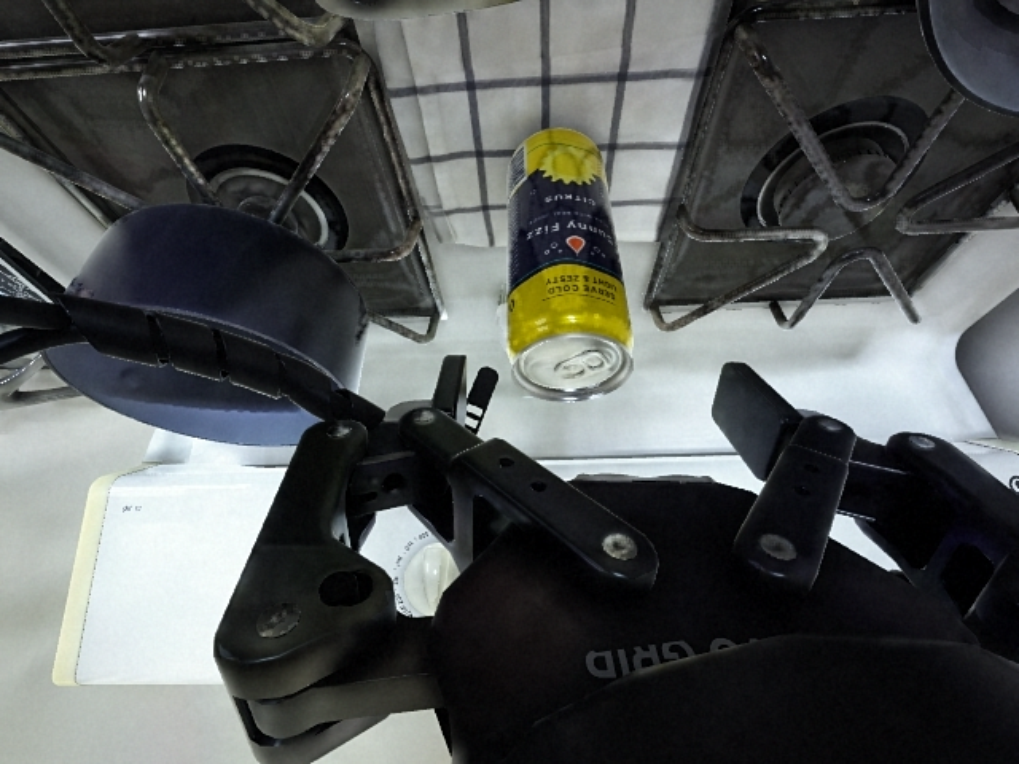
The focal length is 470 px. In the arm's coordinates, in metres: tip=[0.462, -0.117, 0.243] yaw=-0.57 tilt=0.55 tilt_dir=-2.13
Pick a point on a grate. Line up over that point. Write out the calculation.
Grate: pixel (894, 7)
Spot straight below the gripper: (559, 108)
Gap right in the picture ≈ 0.147 m
Gap up in the picture ≈ 0.053 m
Picture right, in the arm's axes = (cos(yaw), sin(yaw)) = (cos(-0.57), sin(-0.57)) = (0.842, -0.540)
Picture up, in the arm's axes = (-sin(yaw), cos(yaw)) = (0.540, 0.842)
Move = gap right × picture right + gap up × picture up = 0.147 × (0.842, -0.540) + 0.053 × (0.540, 0.842) = (0.152, -0.035) m
Goal = tip + move = (0.462, -0.117) + (0.152, -0.035) = (0.614, -0.152) m
Length of the move = √(0.152² + (-0.035)²) = 0.156 m
Lined up already (within 0.02 m)? 0.156 ≥ 0.02, so no
